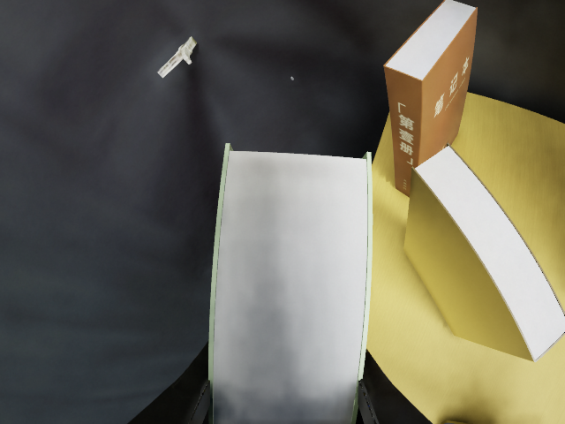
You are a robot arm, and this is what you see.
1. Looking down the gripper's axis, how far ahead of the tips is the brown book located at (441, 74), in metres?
0.199 m
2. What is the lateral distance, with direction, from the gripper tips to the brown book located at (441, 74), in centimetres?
Right: 15.2 cm
